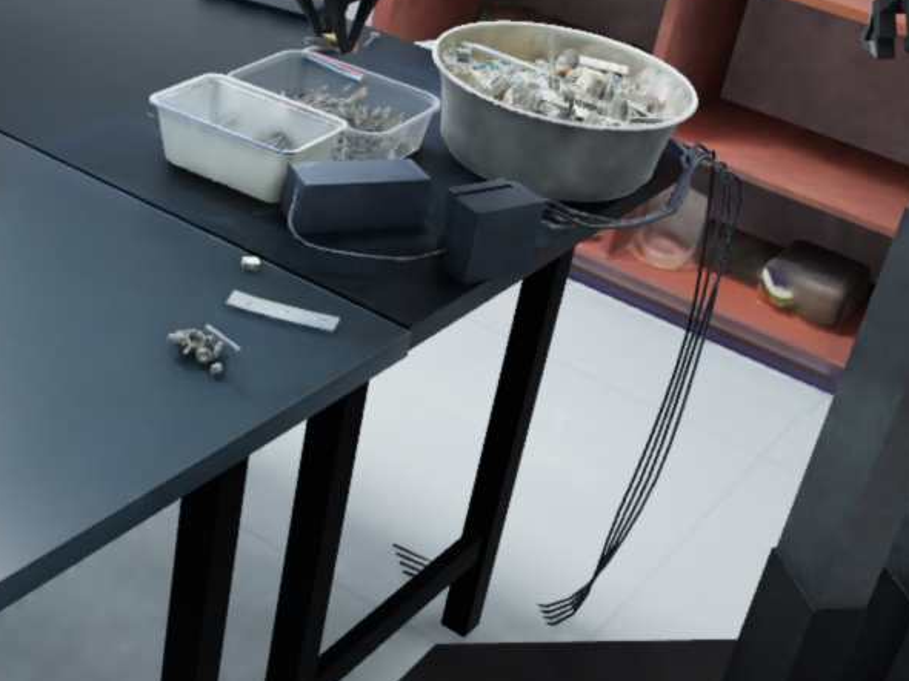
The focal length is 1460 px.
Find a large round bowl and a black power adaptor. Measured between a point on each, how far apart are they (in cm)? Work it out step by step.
Large round bowl: at (620, 163), depth: about 144.9 cm
Black power adaptor: at (496, 234), depth: about 127.8 cm
Offset across the image: about 16.4 cm
Depth offset = 144.9 - 127.8 = 17.1 cm
Distance = sqrt(offset across the image^2 + depth offset^2) = sqrt(16.4^2 + 17.1^2) = 23.7 cm
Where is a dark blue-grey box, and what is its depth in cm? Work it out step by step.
Pixel: (369, 206)
Opposite edges: (283, 198), (428, 193)
Size in the image = sqrt((428 - 283)^2 + (198 - 193)^2) = 145 px
True size: about 13.5 cm
Distance from the camera = focal length * true size / size in the image = 1460 * 13.5 / 145 = 135.9 cm
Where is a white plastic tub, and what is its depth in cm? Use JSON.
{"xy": [186, 119], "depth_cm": 136.6}
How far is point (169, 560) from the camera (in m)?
2.032
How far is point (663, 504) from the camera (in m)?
2.326
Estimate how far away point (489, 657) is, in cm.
158.5
